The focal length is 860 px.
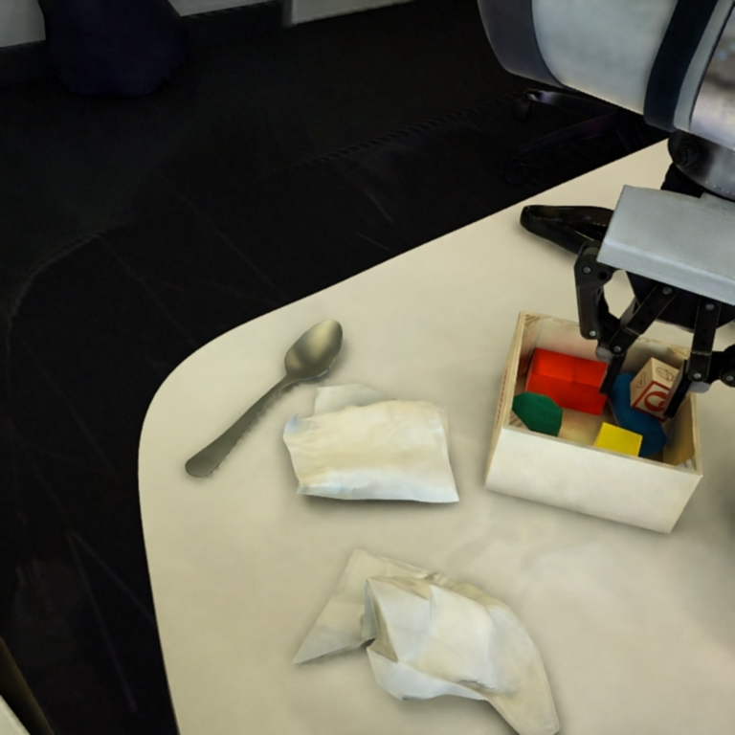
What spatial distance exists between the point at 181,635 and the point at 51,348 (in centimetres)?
136.3

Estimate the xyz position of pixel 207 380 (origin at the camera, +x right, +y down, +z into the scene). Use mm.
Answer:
(-123, 10, 663)

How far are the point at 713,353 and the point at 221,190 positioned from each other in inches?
72.53

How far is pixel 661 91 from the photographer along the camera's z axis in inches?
13.21

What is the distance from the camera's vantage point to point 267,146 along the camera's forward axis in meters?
2.423

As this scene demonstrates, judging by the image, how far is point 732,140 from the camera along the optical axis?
342 mm

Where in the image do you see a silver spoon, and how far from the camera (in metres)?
(321, 357), 0.685 metres

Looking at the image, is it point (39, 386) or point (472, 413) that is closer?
point (472, 413)

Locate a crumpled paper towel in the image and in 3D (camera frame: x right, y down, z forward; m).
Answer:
(438, 642), at (0.039, 0.152, 0.477)

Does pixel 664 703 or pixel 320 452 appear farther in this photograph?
pixel 320 452

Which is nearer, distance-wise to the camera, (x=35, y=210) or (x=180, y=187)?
(x=35, y=210)

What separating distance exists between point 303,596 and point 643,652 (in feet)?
0.691

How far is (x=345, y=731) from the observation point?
0.474 metres

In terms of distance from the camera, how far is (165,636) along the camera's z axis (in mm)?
505

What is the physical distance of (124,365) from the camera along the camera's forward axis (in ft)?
5.686

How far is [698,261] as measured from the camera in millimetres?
404

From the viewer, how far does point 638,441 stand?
0.613m

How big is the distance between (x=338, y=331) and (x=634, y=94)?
0.372 m

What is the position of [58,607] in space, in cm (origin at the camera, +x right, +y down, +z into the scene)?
(-47.6, 36.9, 133.2)
